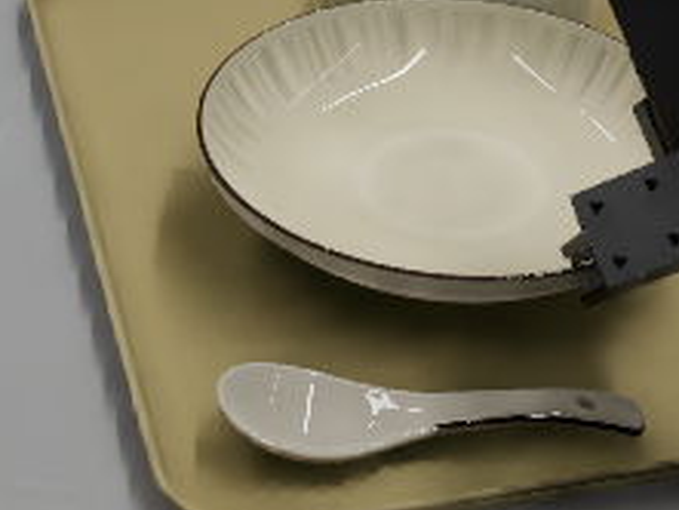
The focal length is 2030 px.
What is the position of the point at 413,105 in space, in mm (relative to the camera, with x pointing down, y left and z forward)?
(-56, -28, 766)

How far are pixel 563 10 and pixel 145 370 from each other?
254mm

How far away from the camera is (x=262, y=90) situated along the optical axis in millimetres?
747

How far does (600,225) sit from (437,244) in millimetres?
153

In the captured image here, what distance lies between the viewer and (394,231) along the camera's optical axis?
2.293 feet

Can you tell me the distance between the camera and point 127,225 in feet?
2.404

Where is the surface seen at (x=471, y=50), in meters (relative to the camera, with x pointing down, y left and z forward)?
(-0.078, -0.051, 0.780)

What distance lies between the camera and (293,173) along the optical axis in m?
0.726

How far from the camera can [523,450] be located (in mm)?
634

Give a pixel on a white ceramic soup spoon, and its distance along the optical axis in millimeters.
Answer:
(278, 422), 634 millimeters

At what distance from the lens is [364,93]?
0.769 meters

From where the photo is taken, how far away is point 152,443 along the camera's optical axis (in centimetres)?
61.5

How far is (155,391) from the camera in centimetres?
65.6
